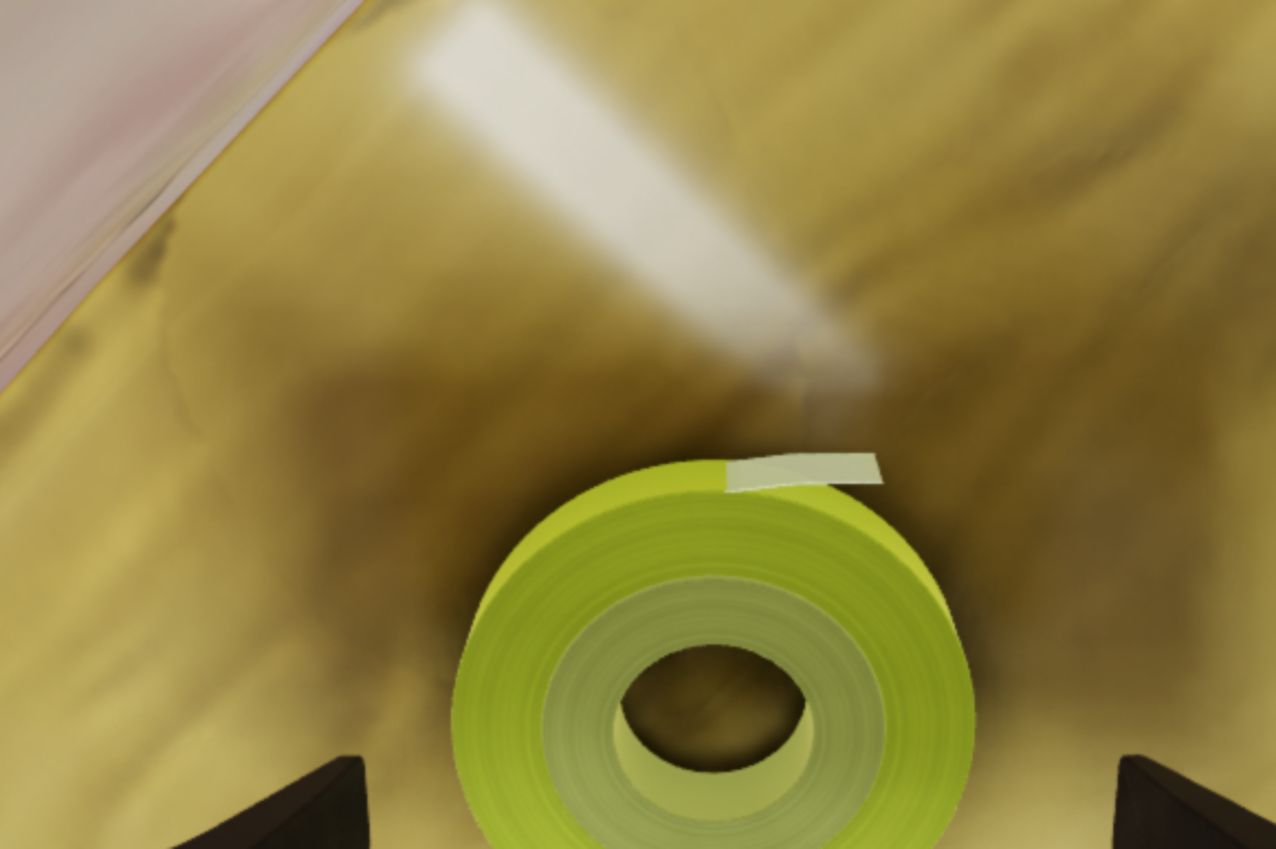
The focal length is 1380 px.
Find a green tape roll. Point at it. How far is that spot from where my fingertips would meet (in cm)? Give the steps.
Where the fingertips would meet: at (741, 802), depth: about 16.4 cm
Green tape roll: at (797, 581), depth: about 17.5 cm
Ahead = object depth - fingertip depth = 17.5 - 16.4 = 1.1 cm
Right of the fingertips: about 0.7 cm
Down from the fingertips: about -2.4 cm
Straight-line distance = sqrt(ahead^2 + right^2 + down^2) = sqrt(1.1^2 + 0.7^2 + (-2.4)^2) = 2.7 cm
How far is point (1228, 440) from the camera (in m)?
0.182
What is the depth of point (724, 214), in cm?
17.4
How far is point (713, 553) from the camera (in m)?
0.174
